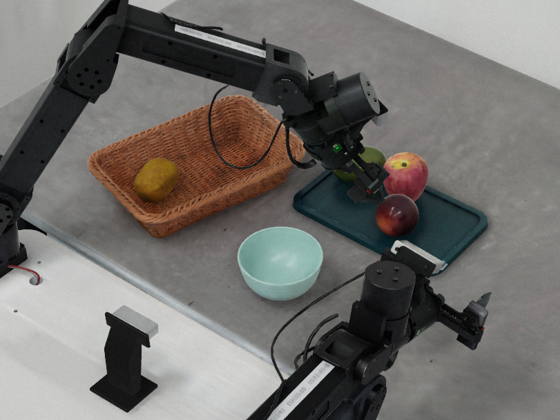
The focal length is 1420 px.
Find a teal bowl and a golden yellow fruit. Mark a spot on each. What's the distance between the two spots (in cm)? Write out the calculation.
Teal bowl: at (288, 254), depth ≈ 205.4 cm
Golden yellow fruit: at (147, 187), depth ≈ 211.7 cm
Difference in the image plane ≈ 23.3 cm
Depth difference = 211.7 − 205.4 = 6.3 cm
Total distance = √(difference in the image plane² + depth difference²) = √(23.3² + 6.3²) = 24.1 cm
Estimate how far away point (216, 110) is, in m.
2.256
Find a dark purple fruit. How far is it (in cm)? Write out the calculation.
Pixel: (404, 222)
Edge pixels: (375, 215), (419, 215)
Span in the image = 419 − 375 = 44 px
True span ≈ 6.4 cm
Depth = focal length × true span / span in the image = 1420 × 6.4 / 44 = 206.5 cm
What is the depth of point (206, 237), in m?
2.109
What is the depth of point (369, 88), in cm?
189.5
